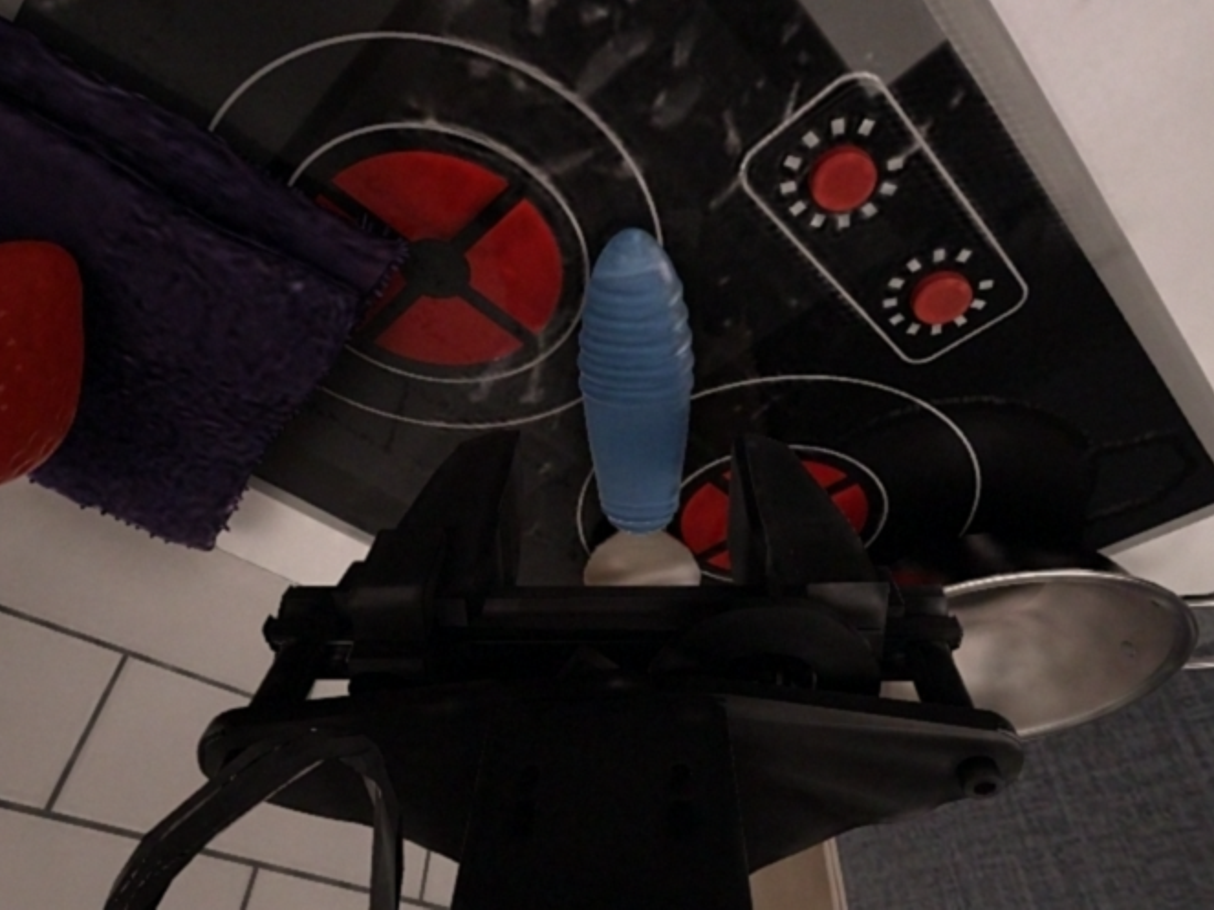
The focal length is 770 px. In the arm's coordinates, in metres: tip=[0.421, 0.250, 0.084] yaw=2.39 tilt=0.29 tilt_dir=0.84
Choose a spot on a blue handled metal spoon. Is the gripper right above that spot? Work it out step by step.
Blue handled metal spoon: at (641, 379)
Where the gripper would land: (623, 434)
Error right in the image ≈ 0.003 m
Error up in the image ≈ 0.015 m
Image right, in the arm's axes = (cos(yaw), sin(yaw)) = (cos(2.39), sin(2.39)) = (-0.731, 0.683)
Image up, in the arm's axes = (-sin(yaw), cos(yaw)) = (-0.683, -0.731)
Move = error right × image right + error up × image up = 0.003 × (-0.731, 0.683) + 0.015 × (-0.683, -0.731) = (-0.012, -0.009) m
New position = tip + move = (0.421, 0.250) + (-0.012, -0.009) = (0.409, 0.241) m
Distance to move = √((-0.012)² + (-0.009)²) = 0.015 m
Lined up (within 0.02 m)? 0.015 < 0.02, so yes
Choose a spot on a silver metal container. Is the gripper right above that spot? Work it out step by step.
Silver metal container: at (1075, 663)
Where the gripper would land: (623, 434)
Error right in the image ≈ 0.136 m
Error up in the image ≈ -0.104 m
Image right, in the arm's axes = (cos(yaw), sin(yaw)) = (cos(2.39), sin(2.39)) = (-0.731, 0.683)
Image up, in the arm's axes = (-sin(yaw), cos(yaw)) = (-0.683, -0.731)
Move = error right × image right + error up × image up = 0.136 × (-0.731, 0.683) + (-0.104) × (-0.683, -0.731) = (-0.028, 0.169) m
New position = tip + move = (0.421, 0.250) + (-0.028, 0.169) = (0.393, 0.419) m
Distance to move = √((-0.028)² + 0.169²) = 0.171 m
Lined up (within 0.02 m)? 0.171 ≥ 0.02, so no
